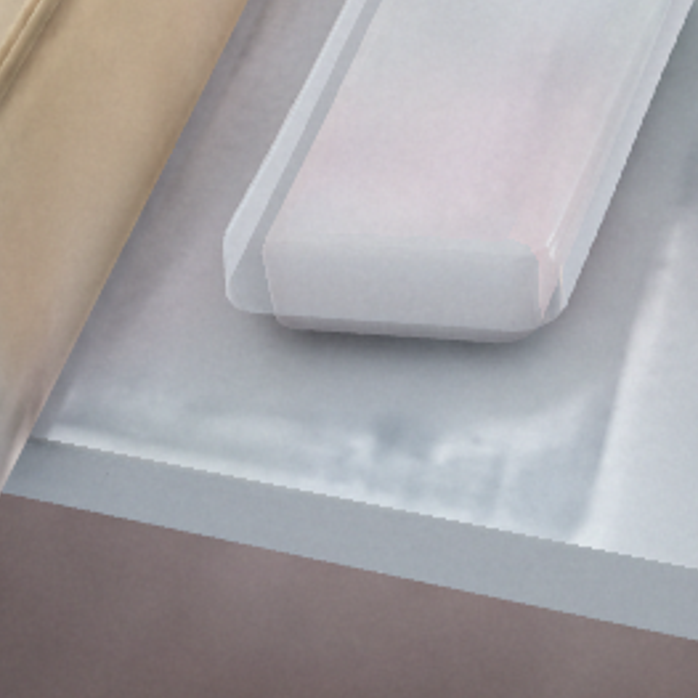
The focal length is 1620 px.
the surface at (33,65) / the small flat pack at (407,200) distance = 5.7 centimeters.
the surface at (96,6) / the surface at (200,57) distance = 4.6 centimeters.
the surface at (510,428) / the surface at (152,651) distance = 86.1 centimeters.
